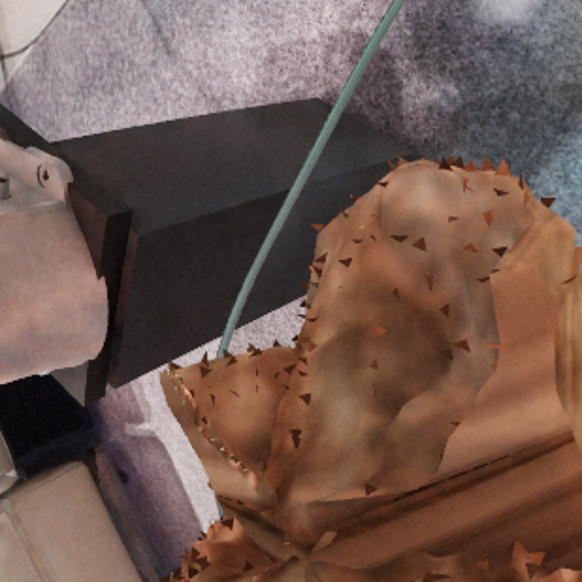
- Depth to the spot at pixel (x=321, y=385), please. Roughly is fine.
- Depth: 3 inches.
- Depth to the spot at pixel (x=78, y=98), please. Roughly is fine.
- Depth: 44 inches.
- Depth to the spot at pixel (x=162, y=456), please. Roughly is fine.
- Depth: 49 inches.
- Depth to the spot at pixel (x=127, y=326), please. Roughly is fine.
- Depth: 21 inches.
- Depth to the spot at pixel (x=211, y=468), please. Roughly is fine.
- Depth: 3 inches.
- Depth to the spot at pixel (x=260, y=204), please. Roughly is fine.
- Depth: 24 inches.
